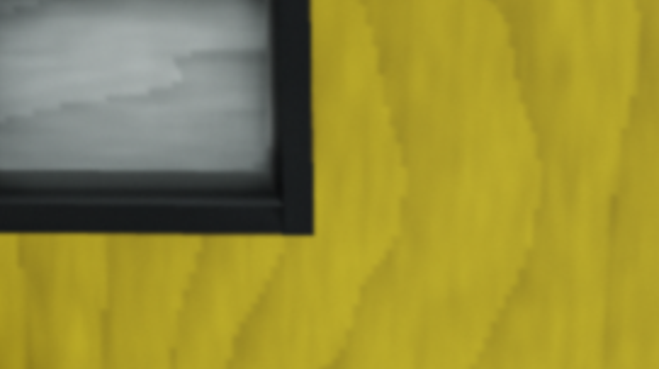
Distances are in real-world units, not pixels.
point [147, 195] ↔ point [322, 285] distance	0.5 inches
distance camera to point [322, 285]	4.8 inches
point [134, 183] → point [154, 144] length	0.2 inches
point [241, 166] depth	5.1 inches
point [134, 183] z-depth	4.9 inches
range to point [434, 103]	4.7 inches
